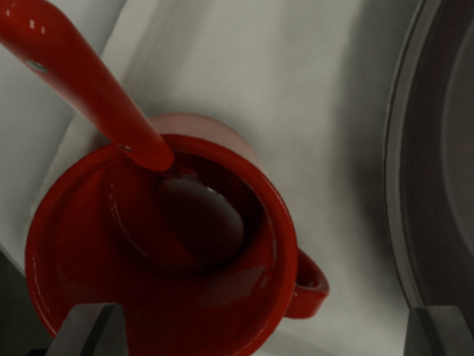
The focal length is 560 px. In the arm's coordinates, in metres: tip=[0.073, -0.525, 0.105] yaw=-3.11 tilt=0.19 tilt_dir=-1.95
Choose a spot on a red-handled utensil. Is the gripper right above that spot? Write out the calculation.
Red-handled utensil: pixel (204, 206)
Where the gripper would land: (248, 177)
Error right in the image ~ -0.018 m
Error up in the image ~ -0.030 m
Image right, in the arm's axes = (cos(yaw), sin(yaw)) = (cos(-3.11), sin(-3.11)) = (-1.000, -0.032)
Image up, in the arm's axes = (-sin(yaw), cos(yaw)) = (0.032, -1.000)
Move = error right * image right + error up * image up = -0.018 * (-1.000, -0.032) + (-0.030) * (0.032, -1.000) = (0.017, 0.031) m
New position = tip + move = (0.073, -0.525) + (0.017, 0.031) = (0.090, -0.494) m
Length of the move = sqrt(0.017**2 + 0.031**2) = 0.035 m
Lined up (within 0.02 m)? 0.035 >= 0.02, so no
